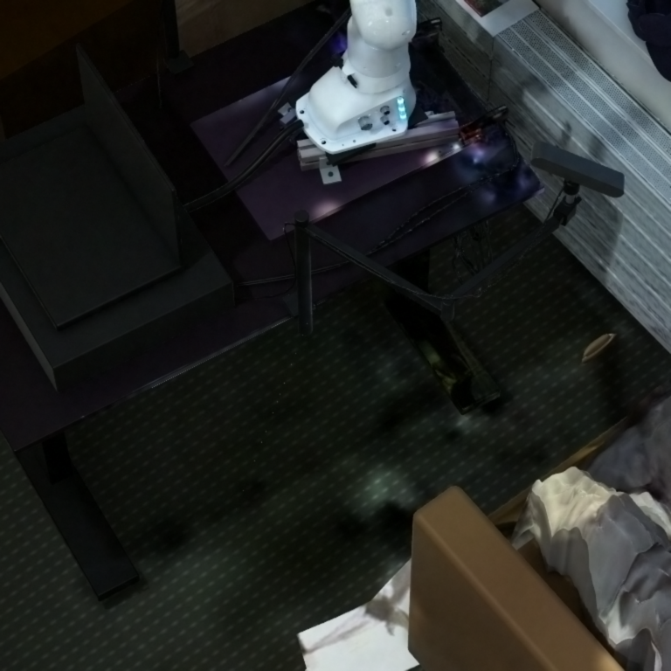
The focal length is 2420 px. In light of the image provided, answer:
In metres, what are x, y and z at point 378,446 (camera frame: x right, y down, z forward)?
(0.090, 0.232, 5.032)

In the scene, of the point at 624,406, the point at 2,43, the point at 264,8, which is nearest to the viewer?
the point at 2,43

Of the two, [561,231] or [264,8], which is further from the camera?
[264,8]

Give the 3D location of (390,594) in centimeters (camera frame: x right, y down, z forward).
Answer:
(11.1, 52.1, 485.6)

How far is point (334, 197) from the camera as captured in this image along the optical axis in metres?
4.44

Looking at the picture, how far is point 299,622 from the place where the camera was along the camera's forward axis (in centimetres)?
483.1

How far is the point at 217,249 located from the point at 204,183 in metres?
0.15

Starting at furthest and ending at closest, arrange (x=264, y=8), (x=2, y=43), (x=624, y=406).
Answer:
(x=264, y=8) → (x=624, y=406) → (x=2, y=43)

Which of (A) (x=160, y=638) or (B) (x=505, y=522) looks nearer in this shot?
(B) (x=505, y=522)

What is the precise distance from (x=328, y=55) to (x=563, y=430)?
3.207 feet

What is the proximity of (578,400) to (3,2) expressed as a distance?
144.5cm

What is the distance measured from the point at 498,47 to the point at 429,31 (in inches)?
9.90

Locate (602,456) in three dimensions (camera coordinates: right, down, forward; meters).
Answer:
(0.489, 0.222, 4.427)

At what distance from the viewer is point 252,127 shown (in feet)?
14.84

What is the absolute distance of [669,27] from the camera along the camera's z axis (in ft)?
14.85

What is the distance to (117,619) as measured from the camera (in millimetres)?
4838

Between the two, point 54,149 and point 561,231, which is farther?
point 561,231

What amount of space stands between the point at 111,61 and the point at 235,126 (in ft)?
1.66

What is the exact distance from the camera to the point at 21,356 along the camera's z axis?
4285 mm

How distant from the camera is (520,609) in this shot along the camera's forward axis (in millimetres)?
4089

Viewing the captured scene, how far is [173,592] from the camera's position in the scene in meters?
4.87

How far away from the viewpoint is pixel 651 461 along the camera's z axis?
4.38 meters

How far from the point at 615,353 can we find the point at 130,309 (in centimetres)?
132.3
